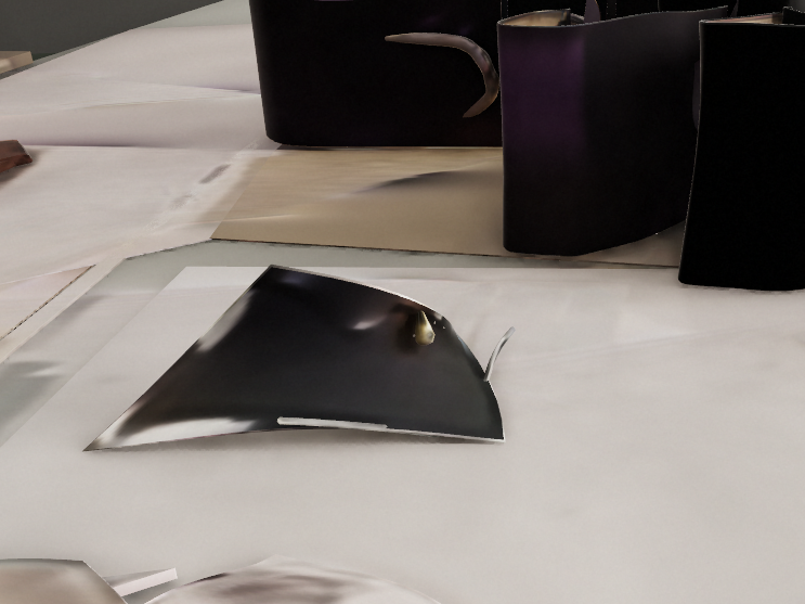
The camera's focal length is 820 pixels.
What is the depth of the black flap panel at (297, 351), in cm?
50.9
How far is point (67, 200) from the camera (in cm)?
105.4
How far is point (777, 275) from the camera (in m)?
0.687
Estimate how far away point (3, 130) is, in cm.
144.4
